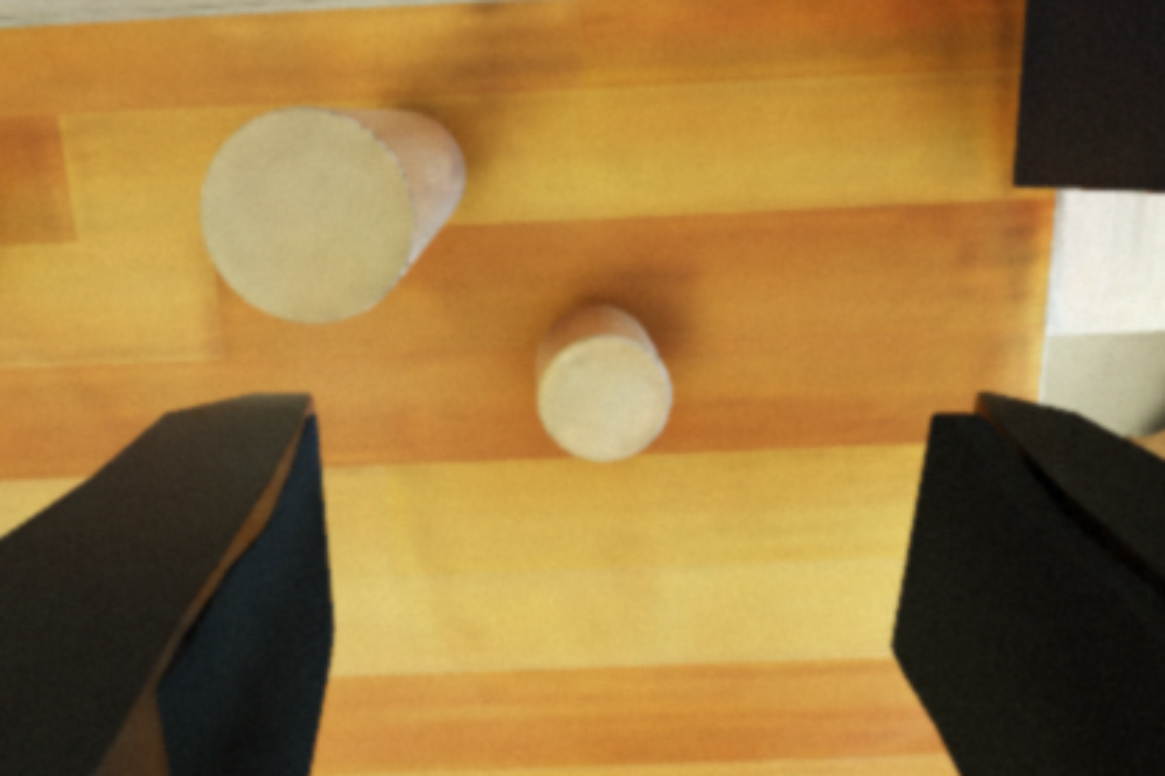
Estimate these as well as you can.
farther item, the tall wooden cylinder at column 326, row 175 vs the short wooden cylinder at column 600, row 345: The short wooden cylinder
breadth of the short wooden cylinder at column 600, row 345: 2.8 centimeters
the tall wooden cylinder at column 326, row 175 span across: 2.8 centimeters
